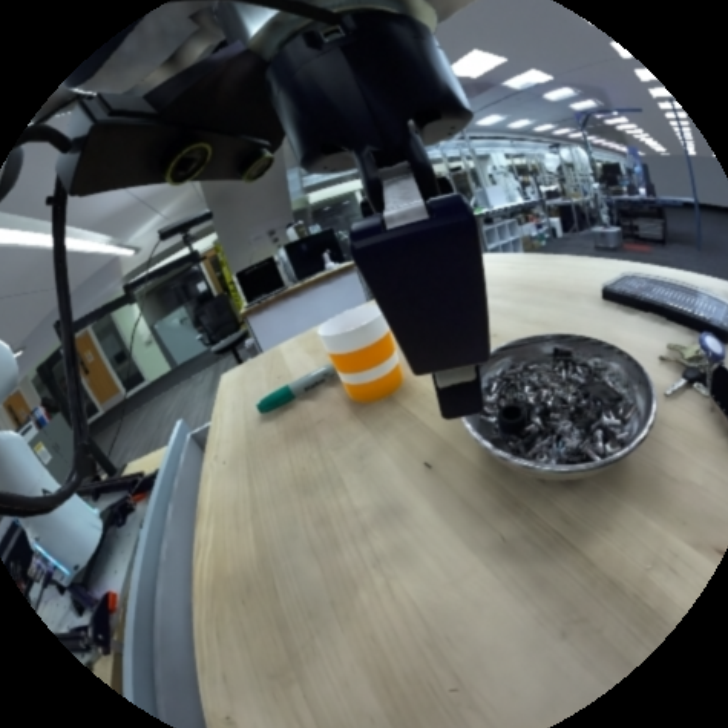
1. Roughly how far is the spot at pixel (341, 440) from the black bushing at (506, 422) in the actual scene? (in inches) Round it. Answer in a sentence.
My estimate is 6 in.
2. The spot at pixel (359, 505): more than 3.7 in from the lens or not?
yes
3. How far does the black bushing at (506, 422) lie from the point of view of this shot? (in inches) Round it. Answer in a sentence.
The black bushing at (506, 422) sits about 6 in away.
